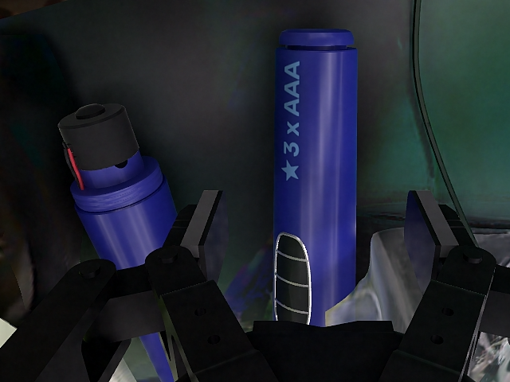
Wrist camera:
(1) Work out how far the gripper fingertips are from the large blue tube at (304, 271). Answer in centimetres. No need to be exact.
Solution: 4 centimetres
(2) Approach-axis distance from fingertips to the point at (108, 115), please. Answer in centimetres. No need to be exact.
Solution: 4 centimetres
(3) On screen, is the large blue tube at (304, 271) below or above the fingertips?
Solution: below
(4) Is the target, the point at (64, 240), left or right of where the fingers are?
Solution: left
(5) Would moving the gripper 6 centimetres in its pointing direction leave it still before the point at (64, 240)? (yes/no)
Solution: no
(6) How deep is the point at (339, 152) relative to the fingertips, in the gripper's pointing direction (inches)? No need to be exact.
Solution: 1 inch
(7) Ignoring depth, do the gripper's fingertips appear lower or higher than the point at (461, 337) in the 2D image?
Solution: higher
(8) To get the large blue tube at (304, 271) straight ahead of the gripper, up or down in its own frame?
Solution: down
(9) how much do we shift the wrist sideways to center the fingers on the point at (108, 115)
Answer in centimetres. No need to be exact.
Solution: left: 8 centimetres
